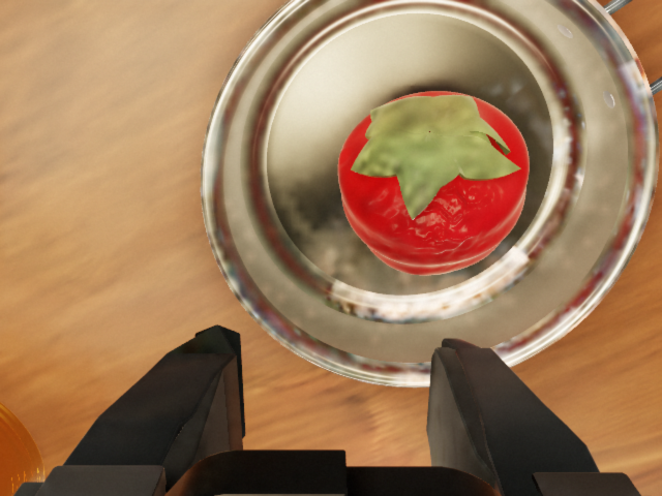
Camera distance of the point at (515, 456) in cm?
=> Around 7 centimeters
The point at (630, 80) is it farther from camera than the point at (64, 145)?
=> No
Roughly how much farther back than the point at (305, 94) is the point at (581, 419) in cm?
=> Around 4 centimeters
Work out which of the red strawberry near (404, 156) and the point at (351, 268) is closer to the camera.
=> The red strawberry near (404, 156)
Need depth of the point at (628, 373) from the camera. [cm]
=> Around 17 centimeters
